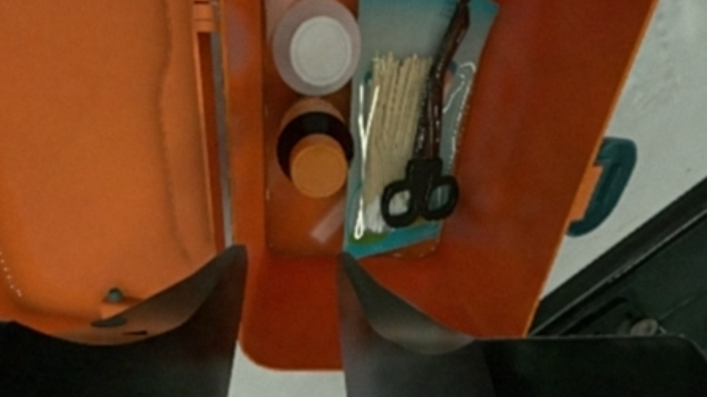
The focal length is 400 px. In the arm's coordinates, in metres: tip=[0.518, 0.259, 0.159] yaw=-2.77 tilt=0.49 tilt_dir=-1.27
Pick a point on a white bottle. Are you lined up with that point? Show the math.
White bottle: at (324, 56)
Spot straight below the gripper: (291, 168)
Offset right in the image ≈ 0.015 m
Offset up in the image ≈ 0.058 m
Image right, in the arm's axes = (cos(yaw), sin(yaw)) = (cos(-2.77), sin(-2.77)) = (-0.932, -0.363)
Image up, in the arm's axes = (-sin(yaw), cos(yaw)) = (0.363, -0.932)
Move = offset right · image right + offset up · image up = 0.015 · (-0.932, -0.363) + 0.058 · (0.363, -0.932) = (0.007, -0.060) m
Goal = tip + move = (0.518, 0.259) + (0.007, -0.060) = (0.525, 0.199) m
Length of the move = √(0.007² + (-0.060)²) = 0.060 m
Lined up (within 0.02 m)? 0.060 ≥ 0.02, so no
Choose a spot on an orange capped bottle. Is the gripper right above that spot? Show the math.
Orange capped bottle: at (310, 172)
Spot straight below the gripper: (291, 168)
Offset right in the image ≈ 0.010 m
Offset up in the image ≈ 0.006 m
Image right, in the arm's axes = (cos(yaw), sin(yaw)) = (cos(-2.77), sin(-2.77)) = (-0.932, -0.363)
Image up, in the arm's axes = (-sin(yaw), cos(yaw)) = (0.363, -0.932)
Move = offset right · image right + offset up · image up = 0.010 · (-0.932, -0.363) + 0.006 · (0.363, -0.932) = (-0.007, -0.009) m
Goal = tip + move = (0.518, 0.259) + (-0.007, -0.009) = (0.511, 0.250) m
Length of the move = √((-0.007)² + (-0.009)²) = 0.011 m
Lined up (within 0.02 m)? 0.011 < 0.02, so yes
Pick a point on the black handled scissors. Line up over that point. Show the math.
Black handled scissors: at (420, 192)
Spot straight below the gripper: (291, 168)
Offset right in the image ≈ 0.089 m
Offset up in the image ≈ -0.031 m
Image right, in the arm's axes = (cos(yaw), sin(yaw)) = (cos(-2.77), sin(-2.77)) = (-0.932, -0.363)
Image up, in the arm's axes = (-sin(yaw), cos(yaw)) = (0.363, -0.932)
Move = offset right · image right + offset up · image up = 0.089 · (-0.932, -0.363) + (-0.031) · (0.363, -0.932) = (-0.094, -0.003) m
Goal = tip + move = (0.518, 0.259) + (-0.094, -0.003) = (0.424, 0.256) m
Length of the move = √((-0.094)² + (-0.003)²) = 0.094 m
Lined up already (within 0.02 m)? 0.094 ≥ 0.02, so no
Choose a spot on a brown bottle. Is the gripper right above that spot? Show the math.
Brown bottle: at (315, 116)
Spot straight below the gripper: (291, 168)
Offset right in the image ≈ 0.013 m
Offset up in the image ≈ 0.026 m
Image right, in the arm's axes = (cos(yaw), sin(yaw)) = (cos(-2.77), sin(-2.77)) = (-0.932, -0.363)
Image up, in the arm's axes = (-sin(yaw), cos(yaw)) = (0.363, -0.932)
Move = offset right · image right + offset up · image up = 0.013 · (-0.932, -0.363) + 0.026 · (0.363, -0.932) = (-0.003, -0.029) m
Goal = tip + move = (0.518, 0.259) + (-0.003, -0.029) = (0.515, 0.230) m
Length of the move = √((-0.003)² + (-0.029)²) = 0.029 m
Lined up (within 0.02 m)? 0.029 ≥ 0.02, so no
